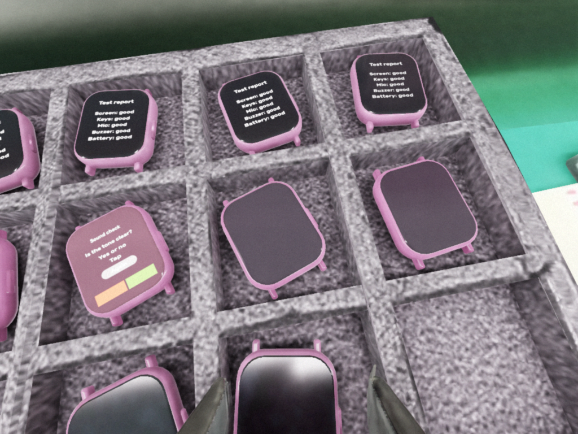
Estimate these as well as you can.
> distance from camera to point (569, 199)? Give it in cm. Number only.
23.0
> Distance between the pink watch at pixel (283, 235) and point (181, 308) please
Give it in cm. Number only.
5.7
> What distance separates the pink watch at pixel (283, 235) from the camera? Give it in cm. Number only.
11.8
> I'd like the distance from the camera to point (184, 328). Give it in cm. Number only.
10.6
